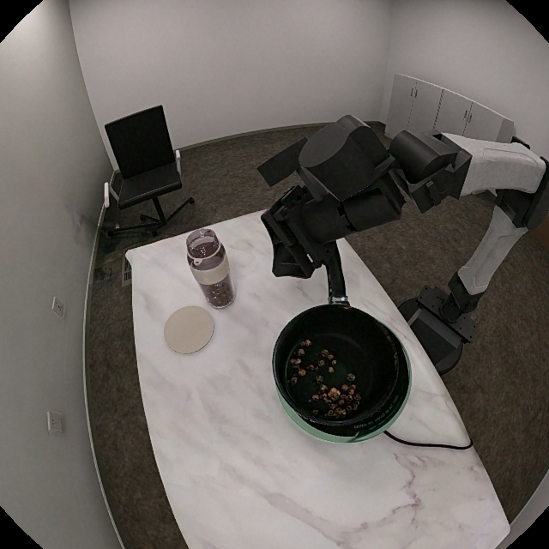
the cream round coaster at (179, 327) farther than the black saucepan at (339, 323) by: 11.8 centimetres
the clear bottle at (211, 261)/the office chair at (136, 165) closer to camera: the clear bottle
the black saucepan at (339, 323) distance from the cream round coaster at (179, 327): 36.3 centimetres
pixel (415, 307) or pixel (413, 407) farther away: pixel (415, 307)
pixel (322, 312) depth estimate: 40.6 centimetres
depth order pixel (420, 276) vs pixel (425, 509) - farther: pixel (420, 276)
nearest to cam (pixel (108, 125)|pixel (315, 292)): pixel (315, 292)
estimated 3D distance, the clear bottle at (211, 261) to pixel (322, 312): 22.6 centimetres
